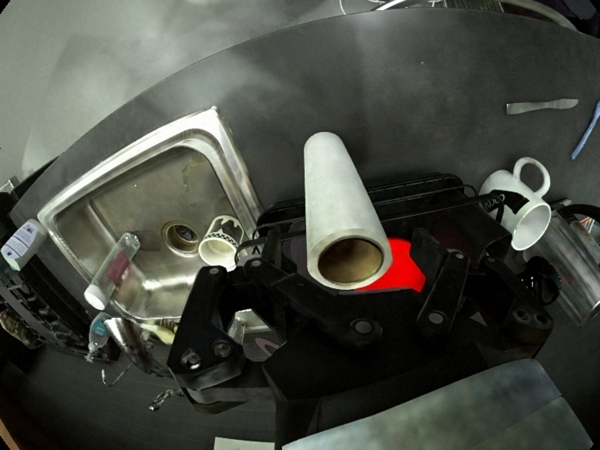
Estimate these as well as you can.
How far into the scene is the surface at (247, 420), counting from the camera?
Looks like 449 millimeters.

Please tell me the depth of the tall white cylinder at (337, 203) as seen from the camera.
I'd say 155 millimeters.

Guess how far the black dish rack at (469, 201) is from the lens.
213 millimeters, roughly.

